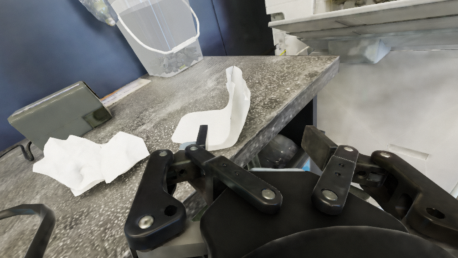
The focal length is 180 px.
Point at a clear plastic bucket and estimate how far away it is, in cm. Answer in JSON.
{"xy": [168, 9], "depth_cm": 48.8}
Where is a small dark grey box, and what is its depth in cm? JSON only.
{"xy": [51, 117], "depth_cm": 38.7}
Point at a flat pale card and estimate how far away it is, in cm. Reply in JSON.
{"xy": [115, 97], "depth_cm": 59.3}
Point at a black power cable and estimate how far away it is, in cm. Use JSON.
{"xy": [26, 157], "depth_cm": 41.6}
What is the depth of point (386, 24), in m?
0.34
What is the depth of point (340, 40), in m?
0.50
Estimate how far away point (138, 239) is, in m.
0.07
